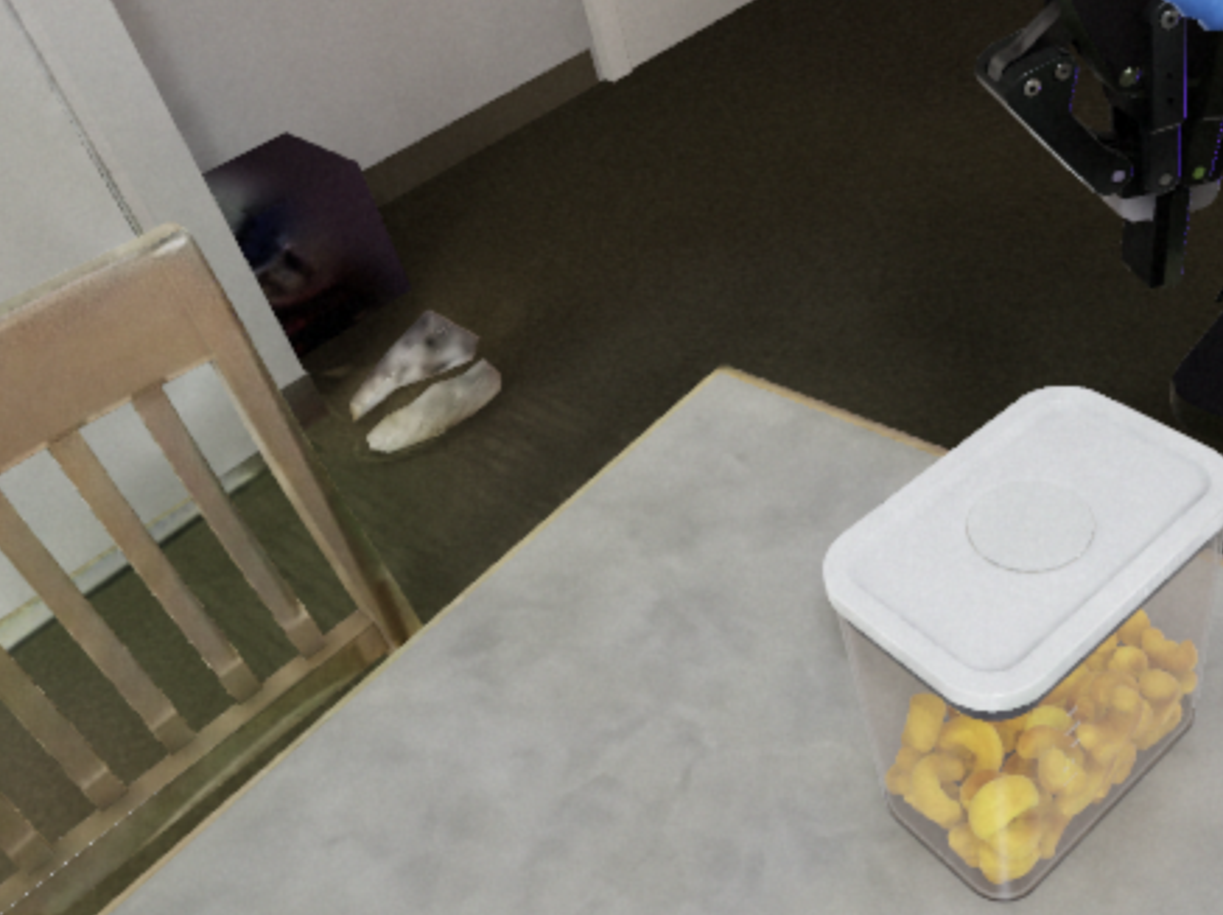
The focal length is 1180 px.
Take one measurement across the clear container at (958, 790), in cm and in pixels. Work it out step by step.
True size ≈ 15.5 cm
Edges: (876, 769), (1200, 692)
Size in the image = √((1200 - 876)² + (769 - 692)²) = 333 px
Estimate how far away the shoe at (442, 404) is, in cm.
203.2
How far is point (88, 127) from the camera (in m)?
1.759
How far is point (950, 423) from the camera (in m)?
1.896
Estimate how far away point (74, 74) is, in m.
1.723
